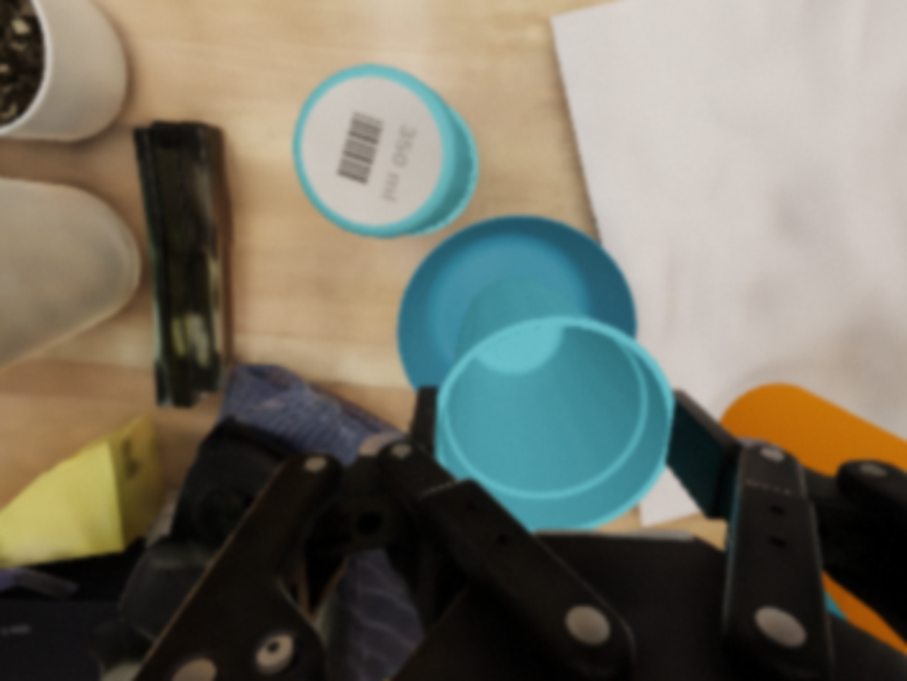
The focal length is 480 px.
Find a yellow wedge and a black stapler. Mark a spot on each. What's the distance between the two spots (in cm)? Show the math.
Yellow wedge: pixel (83, 497), depth ≈ 27.9 cm
Black stapler: pixel (196, 332), depth ≈ 26.9 cm
Offset across the image ≈ 11.8 cm
Depth offset = 27.9 − 26.9 = 1.0 cm
Total distance = √(offset across the image² + depth offset²) = √(11.8² + 1.0²) = 11.8 cm
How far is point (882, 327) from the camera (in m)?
0.265
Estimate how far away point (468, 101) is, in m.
0.258
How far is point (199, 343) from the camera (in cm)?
27.1
